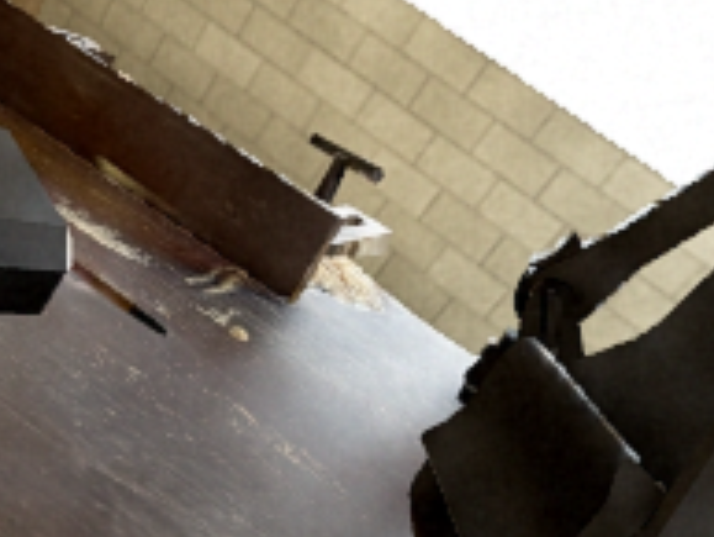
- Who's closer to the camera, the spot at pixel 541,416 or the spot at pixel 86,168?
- The spot at pixel 541,416
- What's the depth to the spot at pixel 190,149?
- Approximately 65.0 centimetres
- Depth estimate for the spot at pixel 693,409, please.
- Approximately 16.1 centimetres
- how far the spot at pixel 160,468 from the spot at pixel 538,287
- Approximately 38.4 centimetres
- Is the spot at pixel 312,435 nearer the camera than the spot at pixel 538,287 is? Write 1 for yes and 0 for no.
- 1
